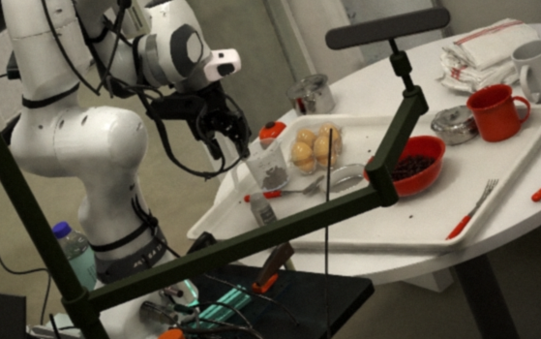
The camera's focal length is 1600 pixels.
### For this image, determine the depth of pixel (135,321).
2.59 m

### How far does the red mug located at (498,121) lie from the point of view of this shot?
3.03 m

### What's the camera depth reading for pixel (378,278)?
2.84 m

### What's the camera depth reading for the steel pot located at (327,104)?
3.46 m

